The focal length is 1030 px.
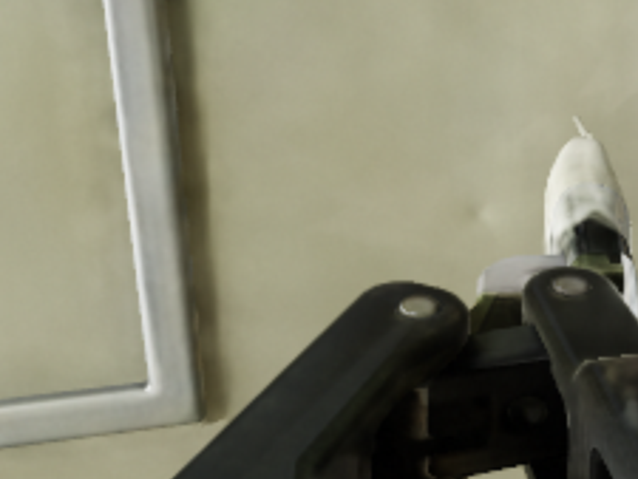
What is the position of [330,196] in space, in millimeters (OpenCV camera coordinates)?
(2, -7, 176)

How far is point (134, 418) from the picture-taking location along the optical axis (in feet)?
0.617

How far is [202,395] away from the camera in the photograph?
0.188m

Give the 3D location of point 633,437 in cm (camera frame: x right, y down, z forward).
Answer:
(2.8, 1.8, 9.0)

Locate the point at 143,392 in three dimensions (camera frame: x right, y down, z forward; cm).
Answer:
(-2.9, 2.6, 18.6)

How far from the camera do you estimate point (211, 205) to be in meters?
0.175

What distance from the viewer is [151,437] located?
19.3 centimetres

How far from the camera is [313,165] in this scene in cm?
17.4

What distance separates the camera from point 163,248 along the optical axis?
0.574 ft

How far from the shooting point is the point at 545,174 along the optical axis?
0.584 ft

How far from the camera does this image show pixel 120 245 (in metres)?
0.177

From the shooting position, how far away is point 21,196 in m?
0.172
